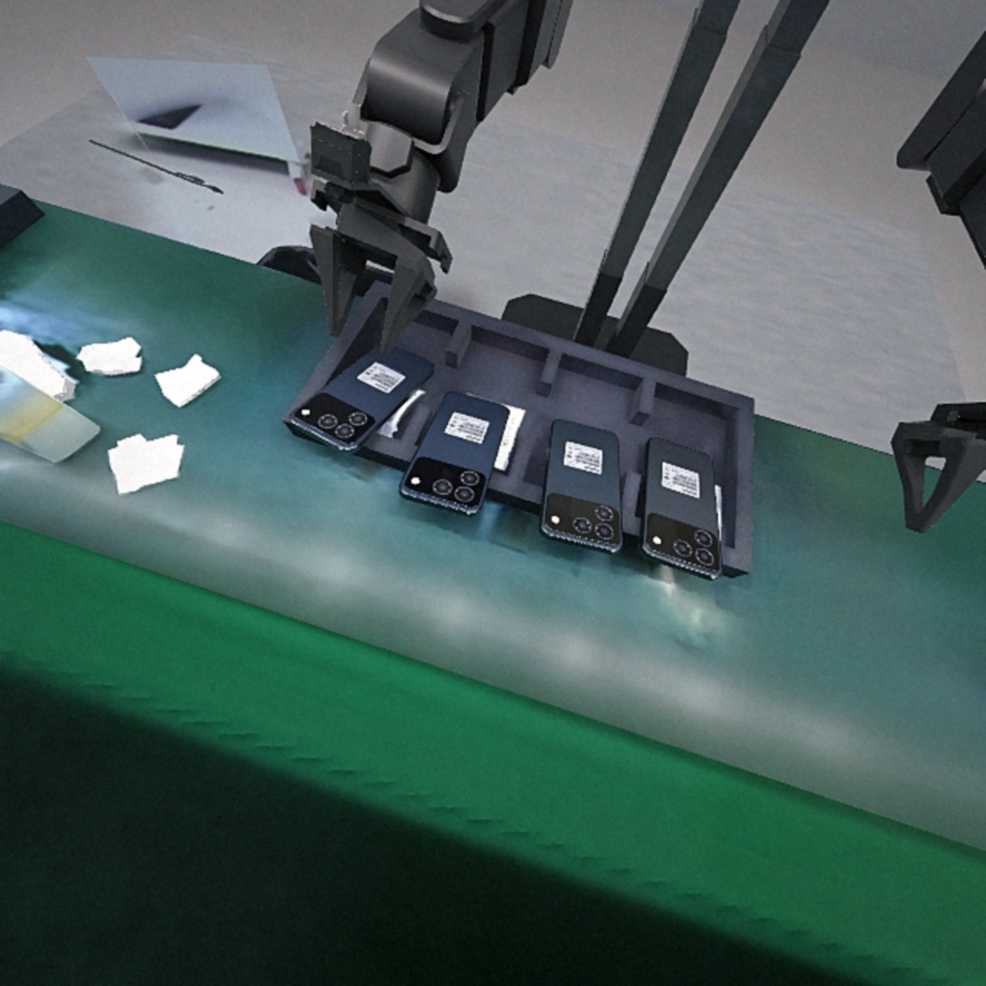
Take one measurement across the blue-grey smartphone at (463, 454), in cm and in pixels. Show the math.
Real span ≈ 7.6 cm
Edges: (420, 442), (494, 464)
Span in pixels = √((494 − 420)² + (464 − 442)²) = 77 px
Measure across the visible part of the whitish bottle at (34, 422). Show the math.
Real span ≈ 5.3 cm
Edges: (20, 446), (51, 395)
Span in pixels = √((51 − 20)² + (446 − 395)²) = 60 px
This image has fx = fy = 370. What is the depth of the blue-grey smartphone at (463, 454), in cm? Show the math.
Depth = focal length × real span ÷ span in pixels = 370 × 7.6 ÷ 77 = 36.5 cm
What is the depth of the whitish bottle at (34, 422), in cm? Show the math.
Depth = focal length × real span ÷ span in pixels = 370 × 5.3 ÷ 60 = 32.7 cm
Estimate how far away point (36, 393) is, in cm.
32.5
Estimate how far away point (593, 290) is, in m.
0.795
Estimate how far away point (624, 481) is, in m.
0.382
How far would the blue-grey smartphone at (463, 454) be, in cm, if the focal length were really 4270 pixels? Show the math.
Depth = focal length × real span ÷ span in pixels = 4270 × 7.6 ÷ 77 = 421.5 cm
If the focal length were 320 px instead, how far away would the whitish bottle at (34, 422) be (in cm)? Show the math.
Depth = focal length × real span ÷ span in pixels = 320 × 5.3 ÷ 60 = 28.3 cm
